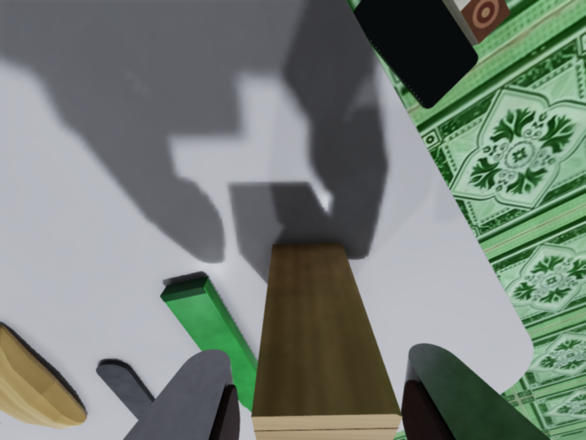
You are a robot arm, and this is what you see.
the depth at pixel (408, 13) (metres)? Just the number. 0.37
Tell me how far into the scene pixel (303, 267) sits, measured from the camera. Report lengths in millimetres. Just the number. 134
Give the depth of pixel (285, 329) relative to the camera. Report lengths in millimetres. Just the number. 99
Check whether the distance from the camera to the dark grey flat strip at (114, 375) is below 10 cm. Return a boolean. False
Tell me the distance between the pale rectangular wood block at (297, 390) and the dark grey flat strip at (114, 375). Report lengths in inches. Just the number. 9
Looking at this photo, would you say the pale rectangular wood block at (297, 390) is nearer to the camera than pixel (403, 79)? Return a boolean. True
